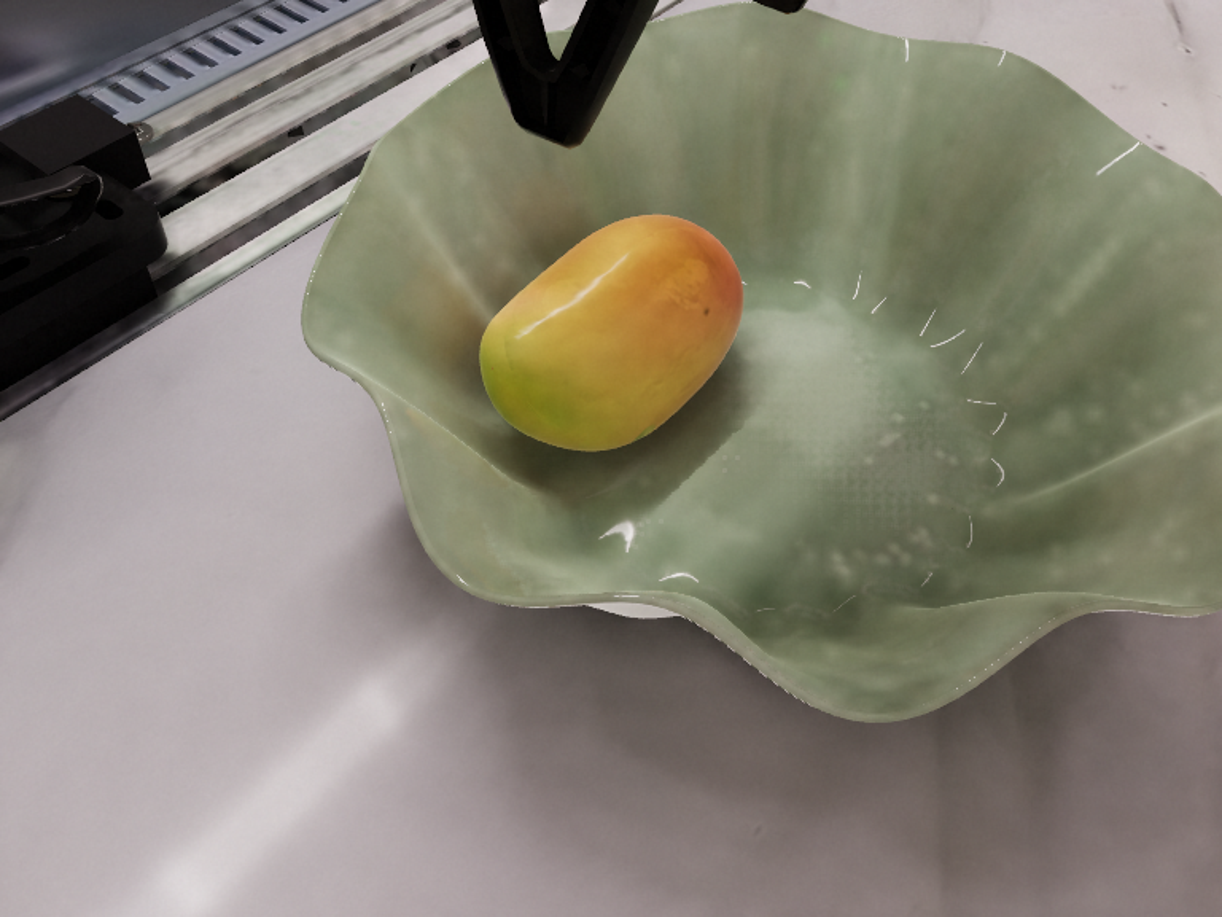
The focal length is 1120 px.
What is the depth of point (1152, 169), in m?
0.30
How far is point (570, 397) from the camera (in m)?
0.27
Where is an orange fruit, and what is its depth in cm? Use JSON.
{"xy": [572, 325], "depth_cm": 26.6}
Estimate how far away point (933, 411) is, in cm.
31.3
